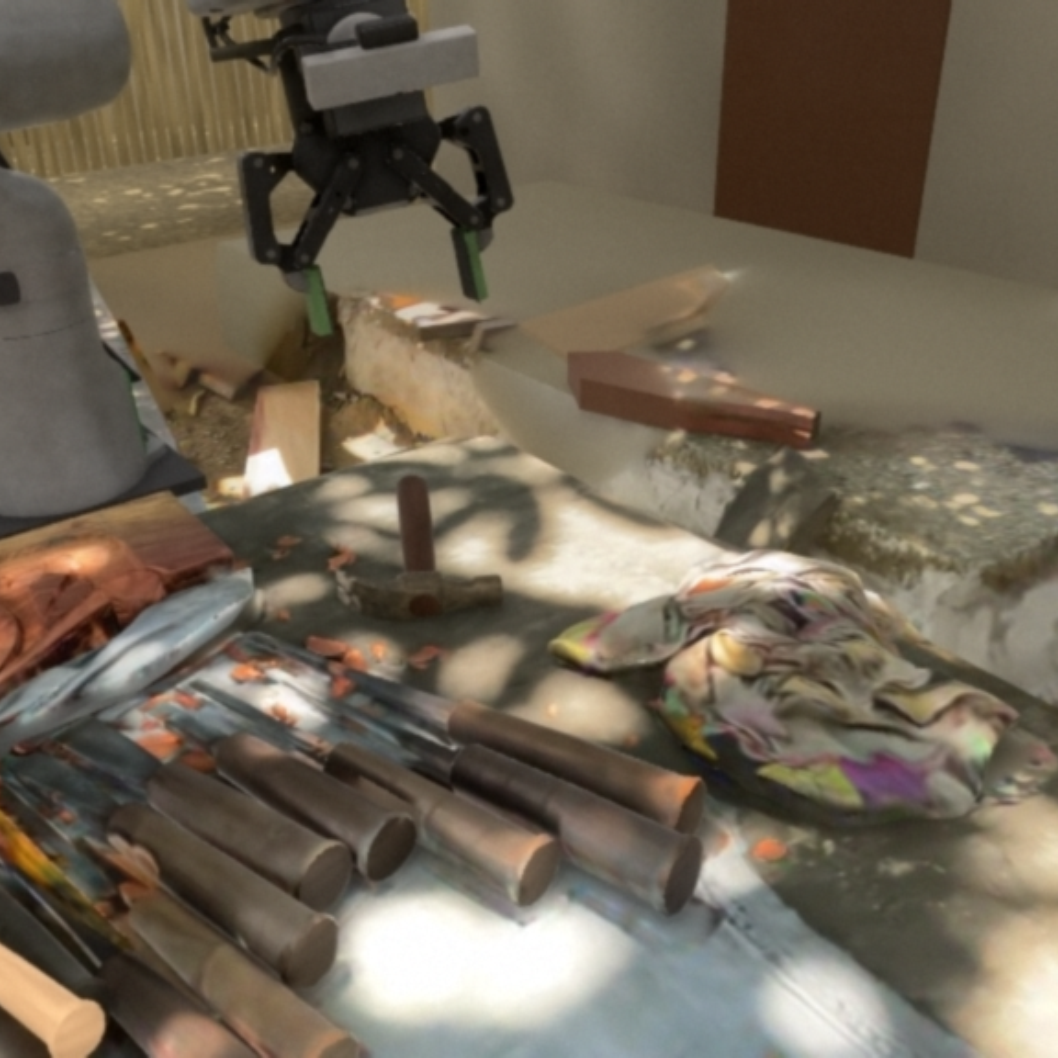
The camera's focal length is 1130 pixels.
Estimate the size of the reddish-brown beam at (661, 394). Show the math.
True size ≈ 58.7 cm
Edges: (567, 372), (819, 432)
Size in the image = √((819 - 567)² + (432 - 372)²) = 259 px
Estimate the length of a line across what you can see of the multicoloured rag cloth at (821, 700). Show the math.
True size ≈ 21.5 cm
Edges: (674, 593), (969, 808)
Size in the image = √((969 - 674)² + (808 - 593)²) = 365 px
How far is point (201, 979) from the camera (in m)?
0.48
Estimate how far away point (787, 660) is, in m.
0.64
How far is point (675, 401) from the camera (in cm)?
241.4
